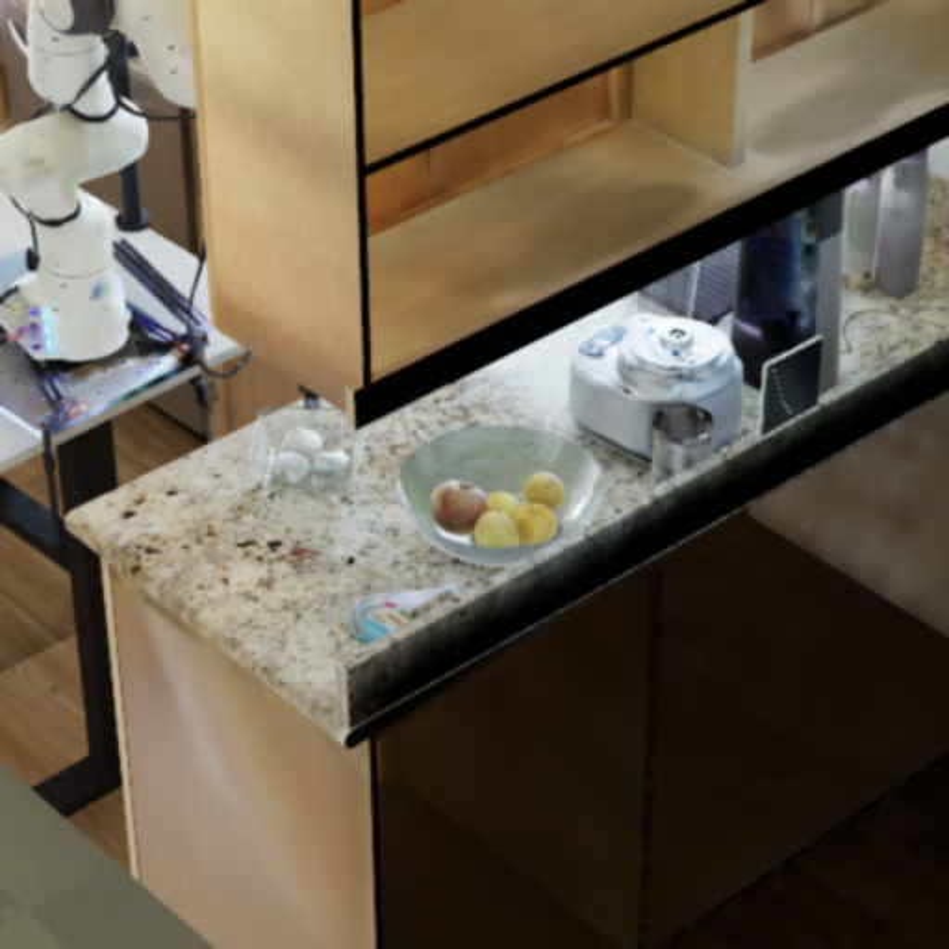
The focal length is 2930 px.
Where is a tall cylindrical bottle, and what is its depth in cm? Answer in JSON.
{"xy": [899, 199], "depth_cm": 464.0}
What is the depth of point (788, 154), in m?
4.10
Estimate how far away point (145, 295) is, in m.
4.75
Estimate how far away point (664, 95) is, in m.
4.11
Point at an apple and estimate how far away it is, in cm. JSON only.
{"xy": [447, 505], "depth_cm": 415.0}
